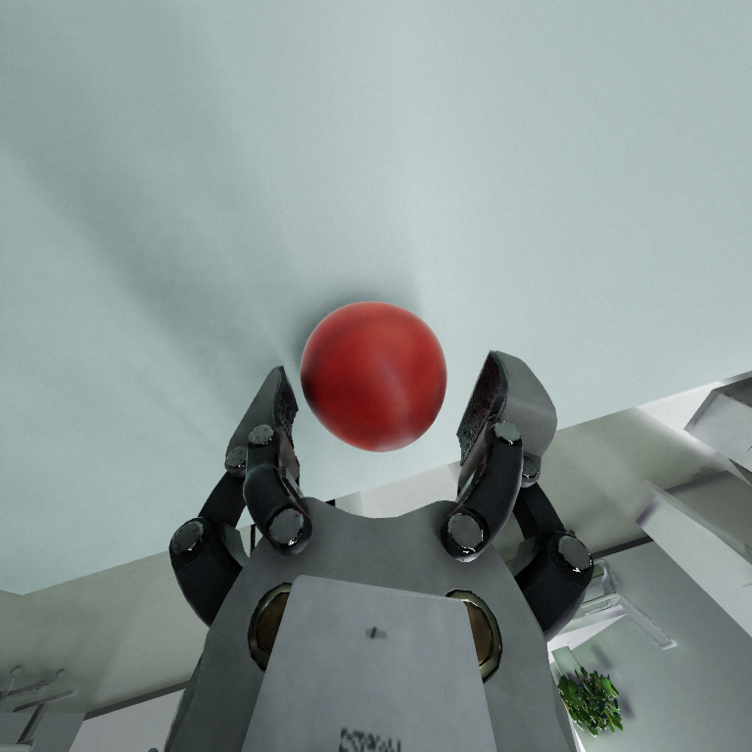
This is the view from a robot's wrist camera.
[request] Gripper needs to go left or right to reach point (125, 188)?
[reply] left
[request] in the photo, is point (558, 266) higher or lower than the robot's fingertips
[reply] higher
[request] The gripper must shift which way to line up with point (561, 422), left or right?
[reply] right
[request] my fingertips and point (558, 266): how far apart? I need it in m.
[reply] 0.124
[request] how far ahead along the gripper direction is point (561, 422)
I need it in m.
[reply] 0.040
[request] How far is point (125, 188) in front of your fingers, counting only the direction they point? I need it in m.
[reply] 0.022
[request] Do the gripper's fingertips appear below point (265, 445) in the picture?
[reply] no
